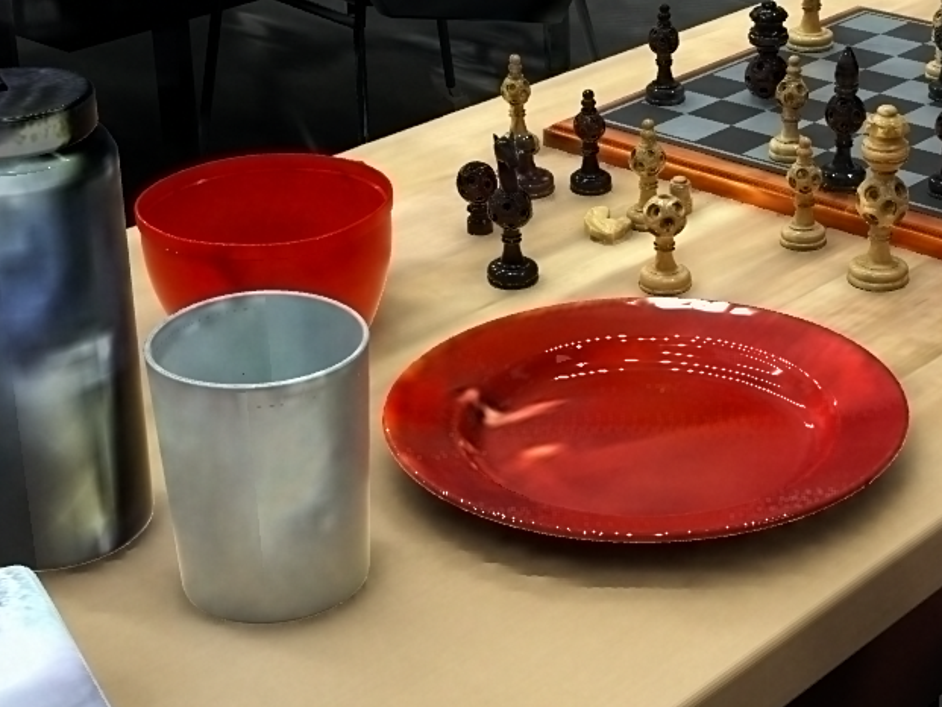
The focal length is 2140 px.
The width across the light grey cup at x=251, y=405 works out to 87 mm.
The distance of the dark water bottle at x=41, y=248 from the red plate at x=549, y=452 is about 272 mm.
